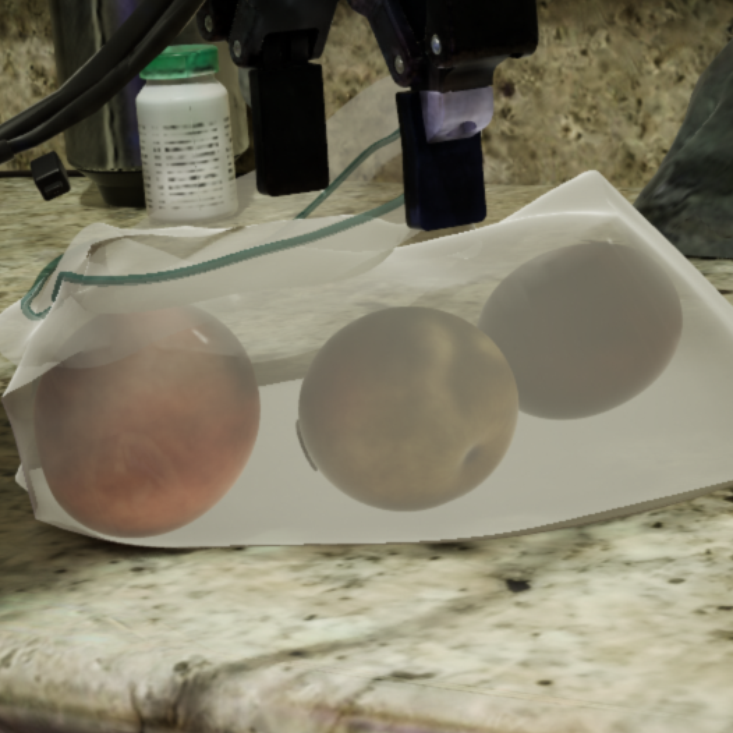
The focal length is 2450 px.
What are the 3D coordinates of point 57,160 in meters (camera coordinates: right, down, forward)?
(-0.066, -0.044, 0.524)

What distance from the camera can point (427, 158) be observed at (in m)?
0.646

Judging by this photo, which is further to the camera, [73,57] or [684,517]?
[73,57]

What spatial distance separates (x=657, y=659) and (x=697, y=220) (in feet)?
1.585

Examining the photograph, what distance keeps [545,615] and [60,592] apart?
5.39 inches

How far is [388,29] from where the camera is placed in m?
0.639

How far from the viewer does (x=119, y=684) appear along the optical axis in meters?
0.610

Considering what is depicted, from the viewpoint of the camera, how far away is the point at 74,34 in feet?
4.068

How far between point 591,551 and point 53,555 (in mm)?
154

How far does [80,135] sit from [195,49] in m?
0.092

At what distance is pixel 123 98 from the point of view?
48.66 inches

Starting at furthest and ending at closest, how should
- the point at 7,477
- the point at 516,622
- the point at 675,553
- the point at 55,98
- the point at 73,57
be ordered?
the point at 73,57
the point at 7,477
the point at 675,553
the point at 516,622
the point at 55,98

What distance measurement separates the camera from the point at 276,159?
0.721 metres

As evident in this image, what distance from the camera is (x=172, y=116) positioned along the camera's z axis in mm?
1194

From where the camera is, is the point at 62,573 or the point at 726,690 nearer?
the point at 726,690

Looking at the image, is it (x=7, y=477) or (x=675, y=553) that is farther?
(x=7, y=477)

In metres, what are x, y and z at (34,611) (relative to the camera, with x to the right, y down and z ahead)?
(-0.088, 0.065, 0.652)

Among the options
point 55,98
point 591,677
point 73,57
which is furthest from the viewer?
point 73,57

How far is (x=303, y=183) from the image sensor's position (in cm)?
72.7

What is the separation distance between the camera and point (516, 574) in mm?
650

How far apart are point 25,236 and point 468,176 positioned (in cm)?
59.4

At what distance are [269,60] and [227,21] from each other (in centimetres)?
2.1

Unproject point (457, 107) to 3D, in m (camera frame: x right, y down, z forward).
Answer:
(0.024, -0.067, 0.635)
